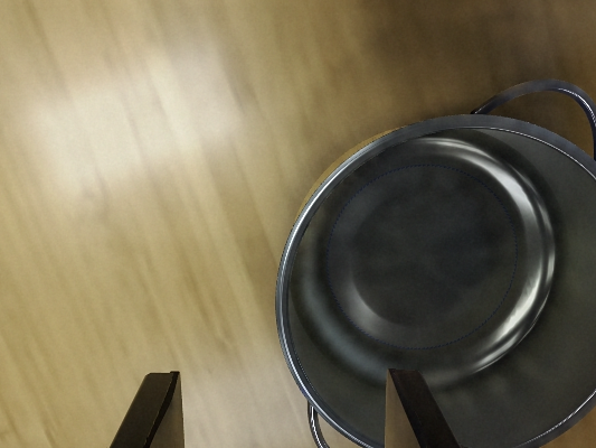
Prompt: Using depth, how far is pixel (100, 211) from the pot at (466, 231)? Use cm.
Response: 15.2 centimetres

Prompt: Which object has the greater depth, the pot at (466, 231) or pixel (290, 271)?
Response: the pot at (466, 231)

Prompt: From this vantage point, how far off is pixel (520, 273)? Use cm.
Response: 24.5 centimetres

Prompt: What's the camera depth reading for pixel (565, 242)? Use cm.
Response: 23.4 centimetres

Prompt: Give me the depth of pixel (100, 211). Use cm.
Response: 23.7 centimetres

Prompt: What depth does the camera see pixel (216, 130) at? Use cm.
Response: 23.1 centimetres

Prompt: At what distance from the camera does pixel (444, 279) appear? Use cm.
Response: 24.5 centimetres

